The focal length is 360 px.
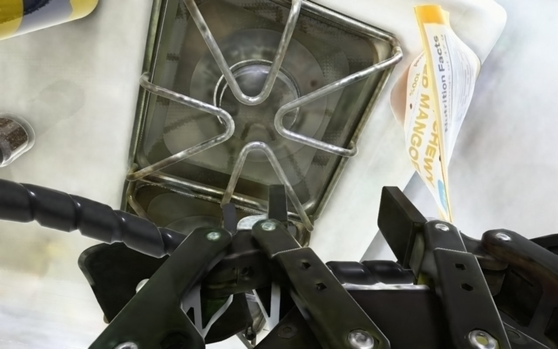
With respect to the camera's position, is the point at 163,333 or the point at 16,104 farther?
the point at 16,104

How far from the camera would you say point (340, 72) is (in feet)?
1.209

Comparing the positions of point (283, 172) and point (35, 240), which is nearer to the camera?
point (283, 172)

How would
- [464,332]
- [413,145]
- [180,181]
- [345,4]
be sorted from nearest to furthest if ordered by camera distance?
[464,332], [413,145], [345,4], [180,181]

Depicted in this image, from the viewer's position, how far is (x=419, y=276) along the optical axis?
12.5 centimetres

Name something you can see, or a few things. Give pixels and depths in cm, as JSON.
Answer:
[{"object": "grate", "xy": [275, 68], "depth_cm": 30.3}]

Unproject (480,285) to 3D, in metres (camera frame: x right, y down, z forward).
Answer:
(0.051, 0.028, 0.091)

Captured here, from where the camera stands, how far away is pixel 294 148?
409 millimetres

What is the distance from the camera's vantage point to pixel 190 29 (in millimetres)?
342

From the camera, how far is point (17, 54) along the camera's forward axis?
0.325m

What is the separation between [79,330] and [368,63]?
51.0cm

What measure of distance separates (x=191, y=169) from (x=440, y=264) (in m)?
0.348

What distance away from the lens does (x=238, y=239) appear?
0.125 meters

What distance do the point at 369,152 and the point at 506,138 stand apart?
12.7 cm

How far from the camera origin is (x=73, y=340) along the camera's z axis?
19.54 inches

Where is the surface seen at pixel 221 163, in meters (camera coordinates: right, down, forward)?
(-0.067, -0.013, 0.415)

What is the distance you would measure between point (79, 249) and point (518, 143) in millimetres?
482

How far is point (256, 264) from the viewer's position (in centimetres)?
12.1
